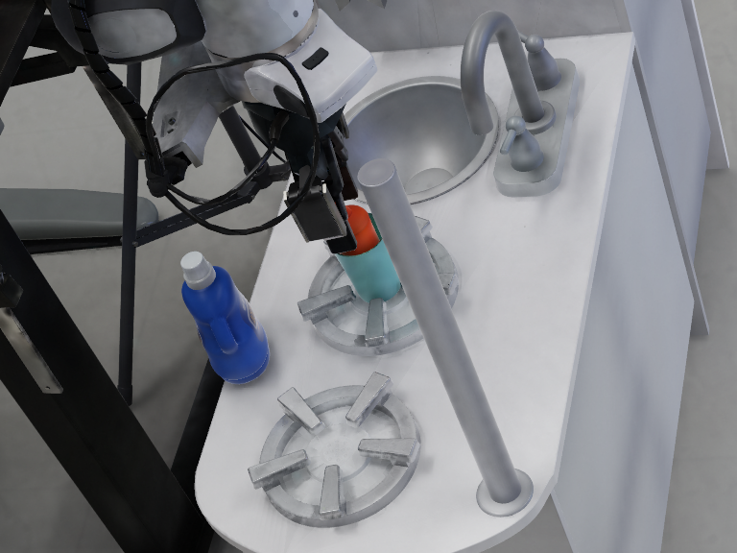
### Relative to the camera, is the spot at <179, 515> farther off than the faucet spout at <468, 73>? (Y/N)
Y

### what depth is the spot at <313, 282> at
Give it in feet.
5.5 feet

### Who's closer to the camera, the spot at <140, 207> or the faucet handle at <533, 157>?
the faucet handle at <533, 157>

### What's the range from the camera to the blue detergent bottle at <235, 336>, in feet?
5.2 feet

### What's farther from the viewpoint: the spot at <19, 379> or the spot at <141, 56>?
the spot at <19, 379>

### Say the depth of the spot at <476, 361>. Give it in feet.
5.2 feet

